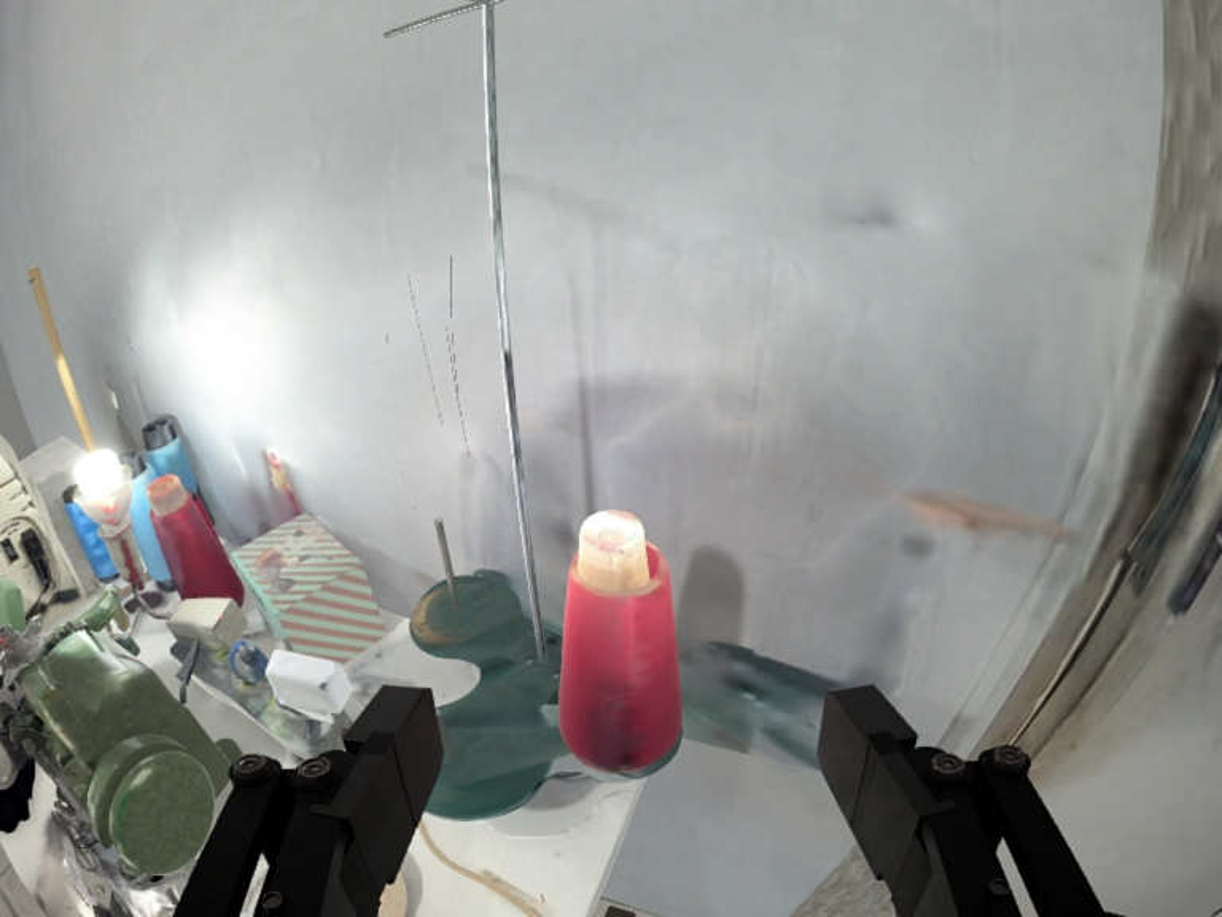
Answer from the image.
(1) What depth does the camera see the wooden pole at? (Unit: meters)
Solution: 0.423
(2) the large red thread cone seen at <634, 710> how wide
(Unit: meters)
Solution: 0.059
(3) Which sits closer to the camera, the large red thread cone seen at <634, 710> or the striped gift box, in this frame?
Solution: large red thread cone
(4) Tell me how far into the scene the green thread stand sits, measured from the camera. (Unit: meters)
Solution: 0.328
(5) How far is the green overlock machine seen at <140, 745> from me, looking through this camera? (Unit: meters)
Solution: 0.255
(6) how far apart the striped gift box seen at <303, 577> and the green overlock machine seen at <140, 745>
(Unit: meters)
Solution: 0.235
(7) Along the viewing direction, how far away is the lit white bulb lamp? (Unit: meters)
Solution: 0.397
